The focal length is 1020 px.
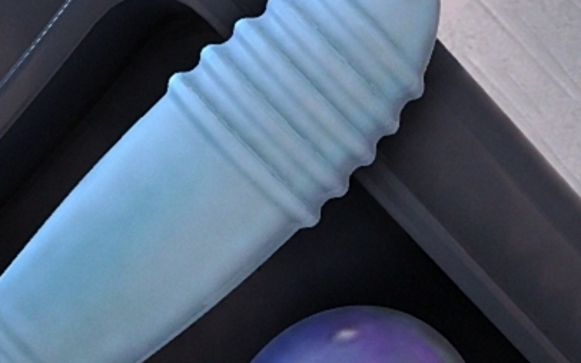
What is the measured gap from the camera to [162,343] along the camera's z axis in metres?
0.126

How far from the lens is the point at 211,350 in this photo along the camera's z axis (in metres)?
0.174

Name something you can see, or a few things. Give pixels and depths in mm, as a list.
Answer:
- blue-handled spoon (332, 63): 120 mm

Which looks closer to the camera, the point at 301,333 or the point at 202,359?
the point at 301,333

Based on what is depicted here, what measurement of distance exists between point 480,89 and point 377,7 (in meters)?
0.025

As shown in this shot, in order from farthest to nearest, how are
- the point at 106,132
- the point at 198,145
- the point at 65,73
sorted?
the point at 106,132
the point at 65,73
the point at 198,145

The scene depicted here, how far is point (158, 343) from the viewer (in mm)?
126

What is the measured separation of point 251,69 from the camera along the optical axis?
121 mm

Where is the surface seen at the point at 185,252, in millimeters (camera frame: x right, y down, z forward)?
(-12, 8, 121)

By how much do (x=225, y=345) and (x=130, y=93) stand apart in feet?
0.147

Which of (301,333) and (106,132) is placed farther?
(106,132)

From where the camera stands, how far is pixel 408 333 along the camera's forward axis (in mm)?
142

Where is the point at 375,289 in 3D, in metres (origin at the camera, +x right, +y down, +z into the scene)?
(0.014, 0.018, 0.170)

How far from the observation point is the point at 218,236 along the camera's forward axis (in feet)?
0.396

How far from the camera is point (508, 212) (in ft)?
0.445

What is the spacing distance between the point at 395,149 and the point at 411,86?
0.014 metres

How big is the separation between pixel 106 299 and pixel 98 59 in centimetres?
4.2

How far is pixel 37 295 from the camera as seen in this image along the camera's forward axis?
124 mm
